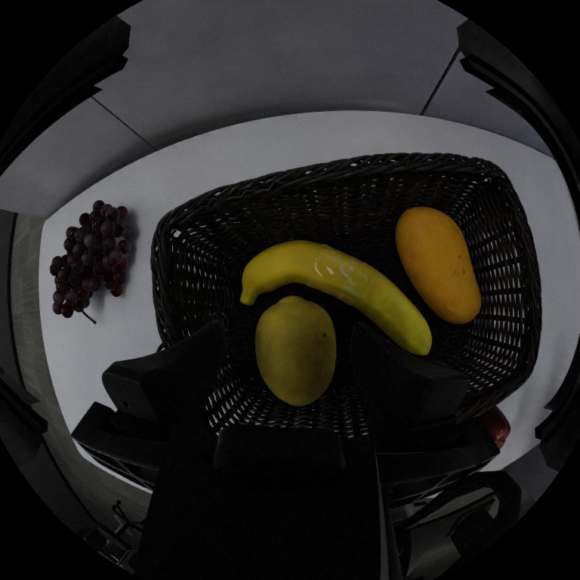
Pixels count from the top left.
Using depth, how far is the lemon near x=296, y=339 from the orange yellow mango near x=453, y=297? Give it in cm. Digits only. 13.2
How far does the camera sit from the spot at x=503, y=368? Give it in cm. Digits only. 12.3
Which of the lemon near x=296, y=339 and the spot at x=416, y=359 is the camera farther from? lemon near x=296, y=339
